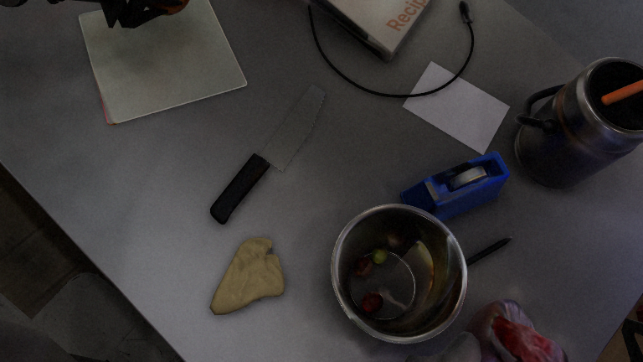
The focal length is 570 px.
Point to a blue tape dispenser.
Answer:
(480, 188)

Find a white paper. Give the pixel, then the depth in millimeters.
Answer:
(459, 119), 934 millimeters

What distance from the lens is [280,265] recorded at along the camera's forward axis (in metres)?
0.810

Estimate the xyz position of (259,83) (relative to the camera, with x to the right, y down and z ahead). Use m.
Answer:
(-0.099, -0.156, 0.914)

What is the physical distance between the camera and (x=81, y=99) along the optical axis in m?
0.866

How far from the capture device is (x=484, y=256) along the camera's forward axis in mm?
854

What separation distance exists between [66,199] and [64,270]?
2.755 ft

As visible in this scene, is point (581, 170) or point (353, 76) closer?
point (581, 170)

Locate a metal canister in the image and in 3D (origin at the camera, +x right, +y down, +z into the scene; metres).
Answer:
(548, 154), at (0.335, -0.039, 0.840)

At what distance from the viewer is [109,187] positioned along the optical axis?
0.825 m

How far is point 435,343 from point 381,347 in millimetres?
79

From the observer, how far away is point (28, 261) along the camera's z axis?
1546 millimetres

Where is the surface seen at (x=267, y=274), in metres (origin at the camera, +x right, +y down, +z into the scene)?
(-0.075, 0.130, 0.795)

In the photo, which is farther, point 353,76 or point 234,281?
point 353,76

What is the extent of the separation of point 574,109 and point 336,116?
1.143ft

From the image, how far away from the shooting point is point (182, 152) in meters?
0.857

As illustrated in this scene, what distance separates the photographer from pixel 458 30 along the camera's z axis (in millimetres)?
998

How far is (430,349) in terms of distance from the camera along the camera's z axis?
804 millimetres

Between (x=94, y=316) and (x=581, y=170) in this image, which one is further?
(x=94, y=316)

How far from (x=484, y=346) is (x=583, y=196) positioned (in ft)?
1.078

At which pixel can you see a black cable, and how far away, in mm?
(464, 11), 999 mm

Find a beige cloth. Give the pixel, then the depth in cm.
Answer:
[240, 291], 78.3 cm

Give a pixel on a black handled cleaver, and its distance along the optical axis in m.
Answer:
[289,130], 0.889 m
